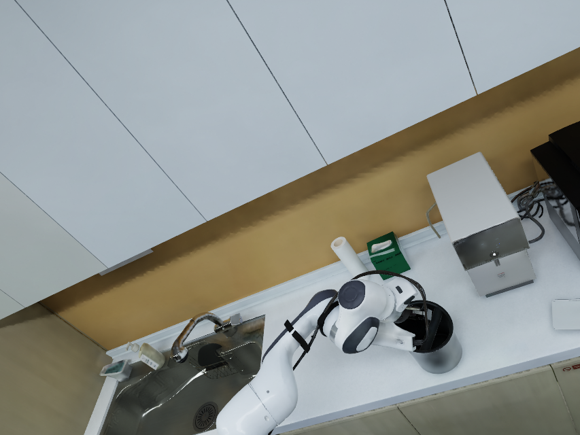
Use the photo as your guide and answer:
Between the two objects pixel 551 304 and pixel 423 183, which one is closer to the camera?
pixel 551 304

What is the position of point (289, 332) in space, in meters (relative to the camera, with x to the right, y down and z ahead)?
(-0.001, 0.275, 1.067)

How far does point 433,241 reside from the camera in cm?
172.8

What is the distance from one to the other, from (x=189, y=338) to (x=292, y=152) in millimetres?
1275

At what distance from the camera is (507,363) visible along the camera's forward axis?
4.124ft

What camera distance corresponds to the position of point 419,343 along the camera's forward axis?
1046 mm

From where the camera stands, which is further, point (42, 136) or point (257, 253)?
point (257, 253)

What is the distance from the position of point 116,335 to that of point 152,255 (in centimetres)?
63.0

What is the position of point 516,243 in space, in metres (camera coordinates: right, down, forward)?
(0.598, 0.069, 1.165)

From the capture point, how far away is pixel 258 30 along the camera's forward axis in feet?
3.299

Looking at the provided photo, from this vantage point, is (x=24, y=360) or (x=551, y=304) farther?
(x=24, y=360)

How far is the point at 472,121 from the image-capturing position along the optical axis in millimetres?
1457

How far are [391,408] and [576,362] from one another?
1.843 feet

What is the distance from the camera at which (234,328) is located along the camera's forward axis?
6.517 ft

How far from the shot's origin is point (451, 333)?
4.138ft

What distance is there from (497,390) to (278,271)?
3.085 ft

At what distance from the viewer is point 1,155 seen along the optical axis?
1234 mm

